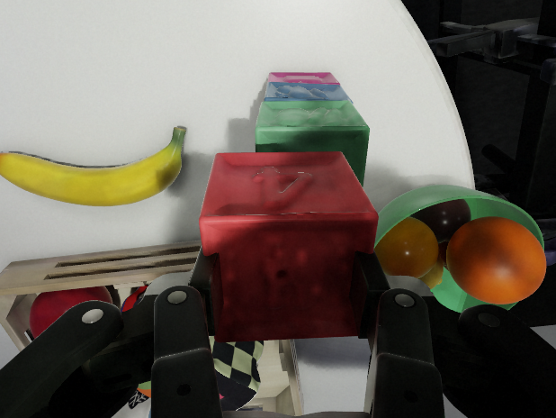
Q: Could you estimate how far the blue cube at <321, 93> is from the camera? Report lengths in m.
A: about 0.240 metres
Q: Is the red cube at <297, 246> or the surface at <303, 40> the nearer one?
A: the red cube at <297, 246>
Q: Would you say the banana at <24, 168> is behind the orange fruit at <482, 249>, depth-wise, from the camera's view? Yes or no?
A: yes
Q: Along the viewing direction, how far away is the surface at <455, 33>? Report lengths in m.
A: about 1.100 metres
Q: the depth at the surface at <518, 107>? Report lengths in m.
A: about 1.379 metres
Q: Camera-to-surface at <291, 186> range? Report lengths in m.
A: about 0.127 metres
